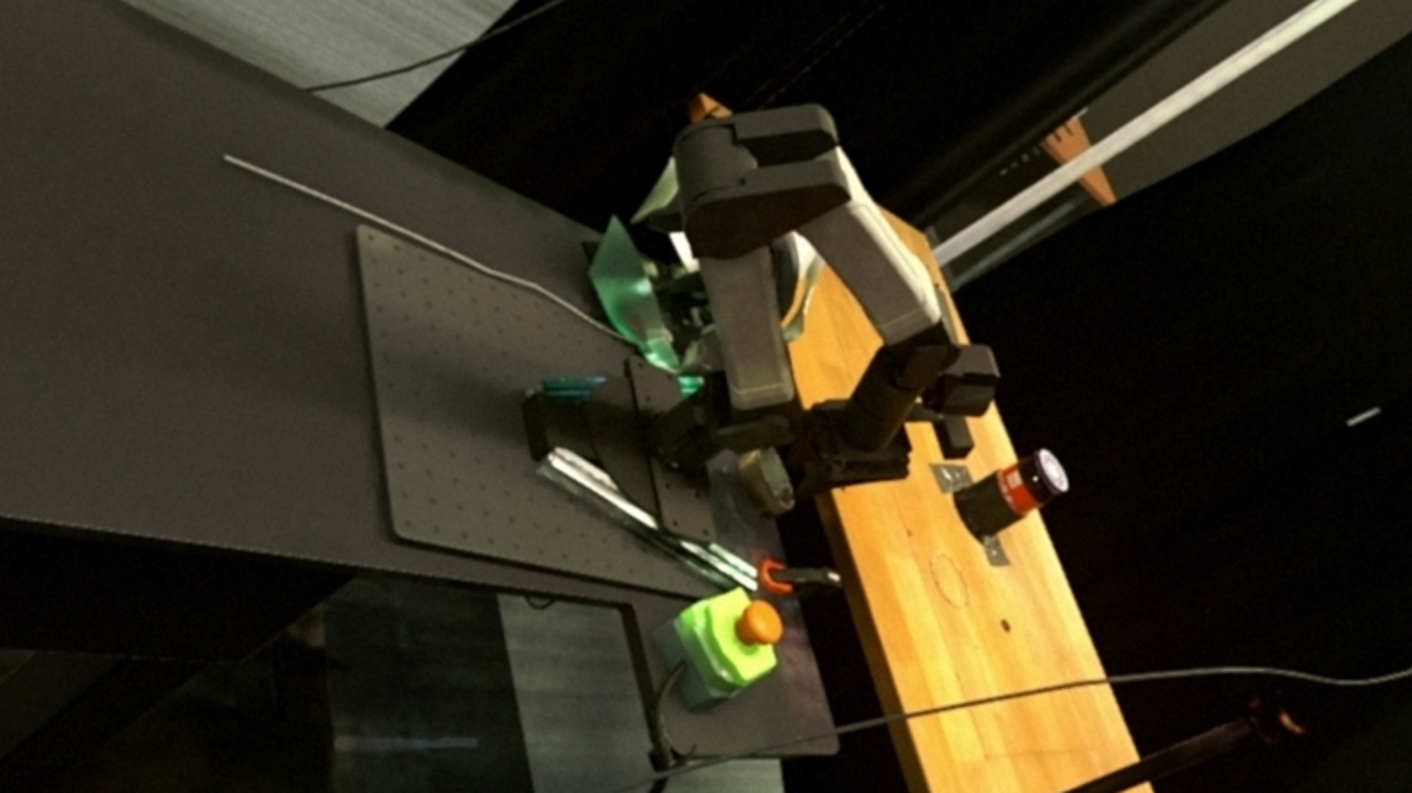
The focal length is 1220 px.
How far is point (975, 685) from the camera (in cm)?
150.3
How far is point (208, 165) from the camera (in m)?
0.954
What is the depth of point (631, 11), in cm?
159.6
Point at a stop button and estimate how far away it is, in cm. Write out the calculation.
Pixel: (727, 636)
Edge pixels: (687, 665), (777, 615)
Size in pixels = √((777 − 687)² + (665 − 615)²) = 103 px
True size ≈ 9.1 cm
Depth = focal length × true size ÷ size in pixels = 1220 × 9.1 ÷ 103 = 107.8 cm
